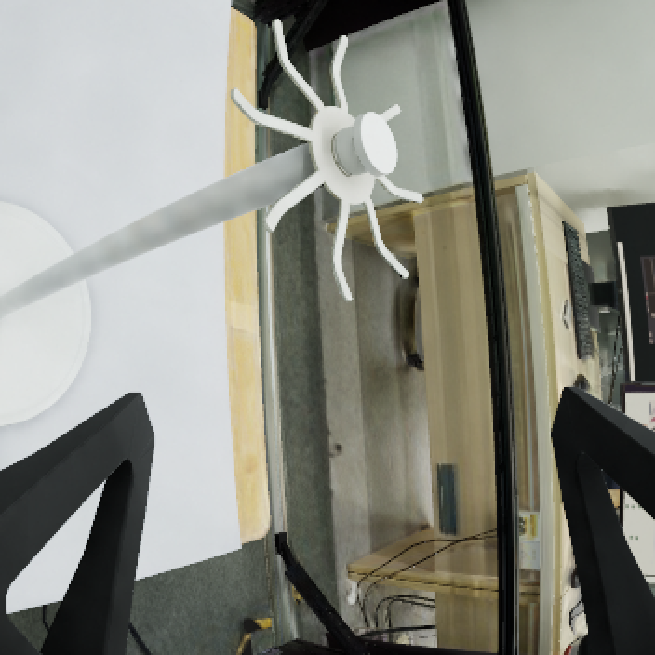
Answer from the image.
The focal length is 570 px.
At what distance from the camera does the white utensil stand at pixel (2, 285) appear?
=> 0.47 m
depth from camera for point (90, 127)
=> 0.57 m
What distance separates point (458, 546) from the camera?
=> 1.58 m
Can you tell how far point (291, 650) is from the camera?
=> 1.41 m
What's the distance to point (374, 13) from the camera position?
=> 1.74 m
